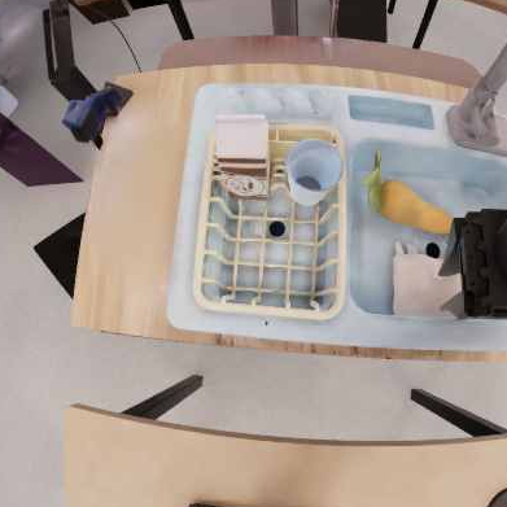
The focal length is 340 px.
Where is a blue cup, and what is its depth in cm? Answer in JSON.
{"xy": [315, 180], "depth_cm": 32.6}
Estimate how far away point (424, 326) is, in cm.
26.6
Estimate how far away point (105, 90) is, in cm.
39.9
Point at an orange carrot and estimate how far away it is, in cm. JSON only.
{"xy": [397, 209], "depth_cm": 29.4}
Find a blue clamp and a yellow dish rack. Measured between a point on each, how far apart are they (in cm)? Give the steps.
Blue clamp: pixel (75, 118), depth: about 38.0 cm
Yellow dish rack: pixel (292, 132), depth: about 30.9 cm
Offset in the image plane: about 26.3 cm
Depth offset = 38.0 - 30.9 = 7.1 cm
Straight-line distance = sqrt(offset in the image plane^2 + depth offset^2) = sqrt(26.3^2 + 7.1^2) = 27.2 cm
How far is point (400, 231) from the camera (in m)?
0.33
